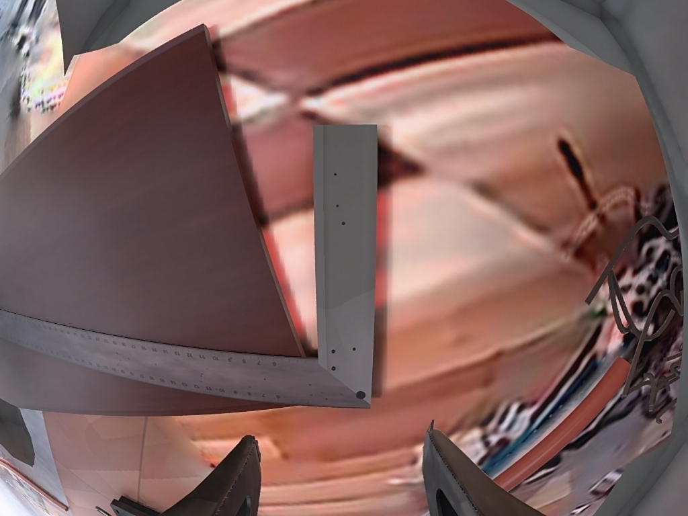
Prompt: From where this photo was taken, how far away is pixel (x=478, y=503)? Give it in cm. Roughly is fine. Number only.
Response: 5

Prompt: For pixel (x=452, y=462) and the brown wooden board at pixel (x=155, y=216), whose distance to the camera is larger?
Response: brown wooden board at pixel (x=155, y=216)

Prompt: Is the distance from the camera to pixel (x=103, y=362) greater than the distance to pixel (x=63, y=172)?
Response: yes

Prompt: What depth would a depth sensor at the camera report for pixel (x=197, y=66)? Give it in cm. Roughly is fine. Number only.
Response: 15

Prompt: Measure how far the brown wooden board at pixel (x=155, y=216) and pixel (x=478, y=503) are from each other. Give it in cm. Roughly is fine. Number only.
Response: 20

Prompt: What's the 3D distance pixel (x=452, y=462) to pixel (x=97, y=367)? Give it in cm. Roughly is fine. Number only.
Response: 27

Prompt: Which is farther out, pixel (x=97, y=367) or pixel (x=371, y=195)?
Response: pixel (x=97, y=367)

